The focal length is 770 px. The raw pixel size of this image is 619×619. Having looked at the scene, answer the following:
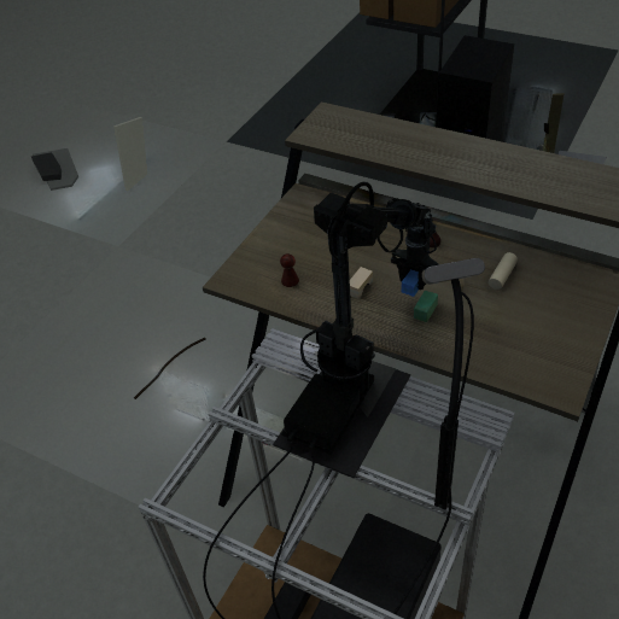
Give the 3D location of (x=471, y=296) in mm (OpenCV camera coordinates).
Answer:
(331, -27, 1560)

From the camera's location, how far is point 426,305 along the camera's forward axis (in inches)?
59.40

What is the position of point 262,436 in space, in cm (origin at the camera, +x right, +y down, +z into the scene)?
(-8.3, 22.4, 135.8)

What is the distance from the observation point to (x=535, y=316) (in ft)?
4.945

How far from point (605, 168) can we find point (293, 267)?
2.278 feet

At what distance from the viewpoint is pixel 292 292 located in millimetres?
1607

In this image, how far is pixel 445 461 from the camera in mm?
1144

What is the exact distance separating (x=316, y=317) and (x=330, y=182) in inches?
17.92

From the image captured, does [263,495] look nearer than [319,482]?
No

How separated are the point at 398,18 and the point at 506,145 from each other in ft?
4.534

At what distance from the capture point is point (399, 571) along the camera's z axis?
1.419 metres

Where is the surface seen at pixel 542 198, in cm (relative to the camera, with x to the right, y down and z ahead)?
(47.6, -22.7, 155.4)

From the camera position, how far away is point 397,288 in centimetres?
159.1

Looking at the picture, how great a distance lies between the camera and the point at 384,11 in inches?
113.25

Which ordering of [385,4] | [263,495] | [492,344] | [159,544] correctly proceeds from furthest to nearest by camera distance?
[385,4] > [263,495] > [492,344] > [159,544]

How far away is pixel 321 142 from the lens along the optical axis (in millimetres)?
1752

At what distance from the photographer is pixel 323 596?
1148 millimetres

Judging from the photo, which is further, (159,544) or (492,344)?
(492,344)

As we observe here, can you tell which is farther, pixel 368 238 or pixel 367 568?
pixel 367 568

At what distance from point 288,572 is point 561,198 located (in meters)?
0.913

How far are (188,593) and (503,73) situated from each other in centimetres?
212.3

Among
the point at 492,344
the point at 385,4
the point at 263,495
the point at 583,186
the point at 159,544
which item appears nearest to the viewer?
the point at 159,544

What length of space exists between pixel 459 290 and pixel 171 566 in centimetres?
74.7
